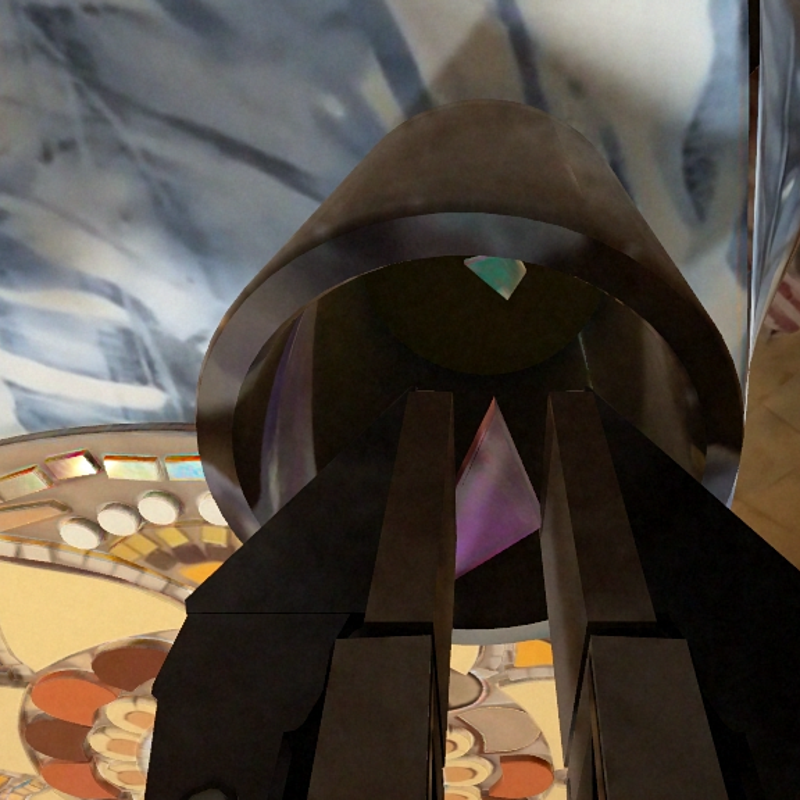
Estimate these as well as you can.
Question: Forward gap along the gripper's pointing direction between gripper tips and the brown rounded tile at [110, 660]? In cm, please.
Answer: 8.5

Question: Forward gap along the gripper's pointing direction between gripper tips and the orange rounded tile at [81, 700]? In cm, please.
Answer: 8.5

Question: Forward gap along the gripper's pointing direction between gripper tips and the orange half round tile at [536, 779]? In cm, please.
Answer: 8.6

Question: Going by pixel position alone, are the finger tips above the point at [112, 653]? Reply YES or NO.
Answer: YES

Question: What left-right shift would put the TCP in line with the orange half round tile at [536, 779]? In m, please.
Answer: right 0.027

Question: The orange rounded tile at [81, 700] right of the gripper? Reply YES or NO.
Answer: NO

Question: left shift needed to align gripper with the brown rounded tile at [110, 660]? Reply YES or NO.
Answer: YES

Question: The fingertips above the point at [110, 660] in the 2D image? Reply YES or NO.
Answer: YES

